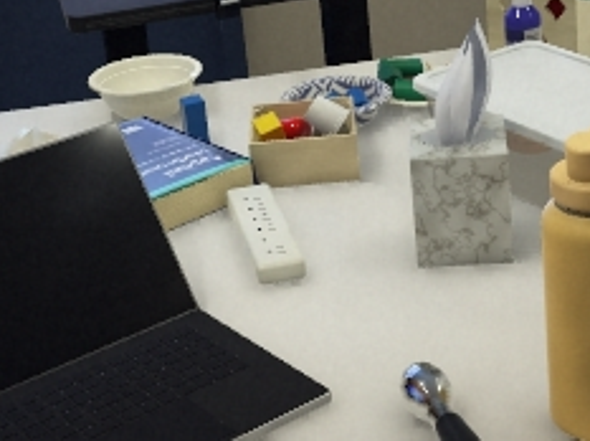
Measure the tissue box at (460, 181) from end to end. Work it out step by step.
True span ≈ 21.5 cm
Edges: (453, 60), (465, 265)
Span in the image = √((465 − 453)² + (265 − 60)²) = 205 px
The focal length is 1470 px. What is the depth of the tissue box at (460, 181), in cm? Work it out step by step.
Distance = focal length × true span ÷ span in the image = 1470 × 21.5 ÷ 205 = 154.2 cm
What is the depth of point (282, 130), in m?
1.796
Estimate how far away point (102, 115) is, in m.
2.066
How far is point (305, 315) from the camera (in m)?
1.469
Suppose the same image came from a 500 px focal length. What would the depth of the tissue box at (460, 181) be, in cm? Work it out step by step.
Distance = focal length × true span ÷ span in the image = 500 × 21.5 ÷ 205 = 52.4 cm
